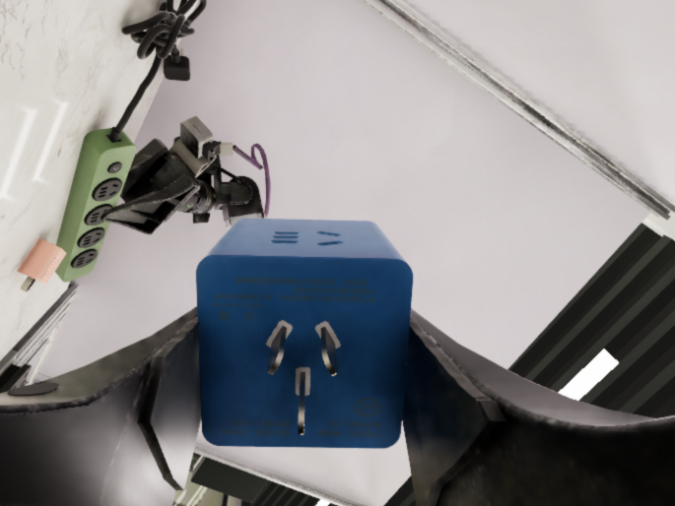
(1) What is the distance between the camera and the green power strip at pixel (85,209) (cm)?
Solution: around 48.7 cm
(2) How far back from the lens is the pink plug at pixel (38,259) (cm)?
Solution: around 46.0 cm
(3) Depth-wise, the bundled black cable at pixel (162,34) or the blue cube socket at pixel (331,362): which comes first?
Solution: the blue cube socket
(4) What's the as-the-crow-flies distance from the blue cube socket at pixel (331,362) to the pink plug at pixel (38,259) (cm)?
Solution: around 48.4 cm
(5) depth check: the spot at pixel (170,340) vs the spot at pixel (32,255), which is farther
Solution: the spot at pixel (32,255)
